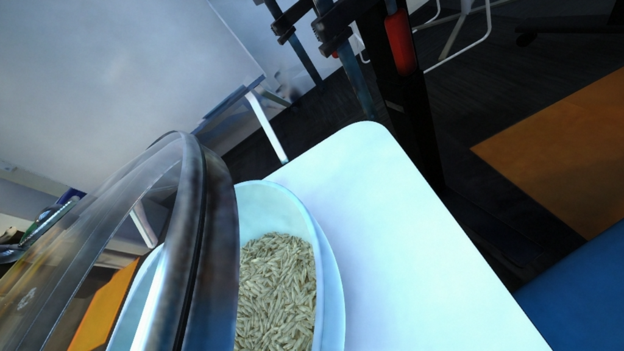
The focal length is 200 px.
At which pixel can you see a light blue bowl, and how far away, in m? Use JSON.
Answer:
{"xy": [270, 205], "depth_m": 0.147}

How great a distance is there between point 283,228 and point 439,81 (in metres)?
1.206

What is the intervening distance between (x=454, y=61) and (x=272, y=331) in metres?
1.370

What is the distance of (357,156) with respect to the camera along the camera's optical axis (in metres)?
0.199

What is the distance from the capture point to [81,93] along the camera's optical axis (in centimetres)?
103.0

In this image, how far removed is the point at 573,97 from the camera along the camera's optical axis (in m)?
0.671

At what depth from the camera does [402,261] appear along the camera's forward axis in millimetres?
129

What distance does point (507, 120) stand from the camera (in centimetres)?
74.4

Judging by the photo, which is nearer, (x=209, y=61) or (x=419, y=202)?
(x=419, y=202)

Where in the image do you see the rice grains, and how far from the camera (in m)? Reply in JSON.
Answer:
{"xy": [259, 317], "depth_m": 0.132}

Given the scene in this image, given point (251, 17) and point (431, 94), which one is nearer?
point (431, 94)

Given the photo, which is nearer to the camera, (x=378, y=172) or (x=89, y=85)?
(x=378, y=172)

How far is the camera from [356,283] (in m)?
0.137

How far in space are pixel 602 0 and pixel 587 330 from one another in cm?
136.3

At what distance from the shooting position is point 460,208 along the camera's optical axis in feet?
1.949

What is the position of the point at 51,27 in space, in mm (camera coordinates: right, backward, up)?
(-1091, -849, 621)

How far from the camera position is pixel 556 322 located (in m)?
0.199

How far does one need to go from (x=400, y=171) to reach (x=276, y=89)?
5.726 ft

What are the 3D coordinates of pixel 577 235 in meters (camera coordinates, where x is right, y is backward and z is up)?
(0.666, -0.507, -0.150)
